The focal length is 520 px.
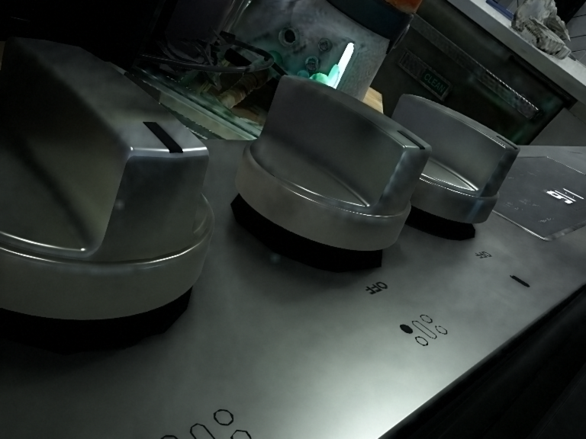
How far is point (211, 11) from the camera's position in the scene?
0.514 m

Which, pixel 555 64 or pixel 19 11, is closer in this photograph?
pixel 19 11

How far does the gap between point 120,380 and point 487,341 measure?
0.096 meters

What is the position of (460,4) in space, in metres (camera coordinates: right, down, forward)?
(0.407, -0.523, 1.268)

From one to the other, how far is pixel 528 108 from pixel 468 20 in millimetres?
284

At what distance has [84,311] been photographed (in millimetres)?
84

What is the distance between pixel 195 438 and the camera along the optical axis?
8.1 cm

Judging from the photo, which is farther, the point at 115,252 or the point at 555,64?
the point at 555,64

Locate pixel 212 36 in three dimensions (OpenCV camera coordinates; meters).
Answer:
(-0.084, -0.191, 0.545)

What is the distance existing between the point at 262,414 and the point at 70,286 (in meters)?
0.038

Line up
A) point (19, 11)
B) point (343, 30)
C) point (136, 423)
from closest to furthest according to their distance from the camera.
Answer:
point (136, 423), point (19, 11), point (343, 30)

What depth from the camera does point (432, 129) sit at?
7.96 inches

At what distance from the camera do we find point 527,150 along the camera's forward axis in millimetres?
468

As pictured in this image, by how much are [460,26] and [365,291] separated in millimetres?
1327

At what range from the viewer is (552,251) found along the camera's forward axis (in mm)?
226

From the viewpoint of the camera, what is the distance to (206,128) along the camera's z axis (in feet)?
1.721

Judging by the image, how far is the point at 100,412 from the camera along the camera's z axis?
0.261 feet
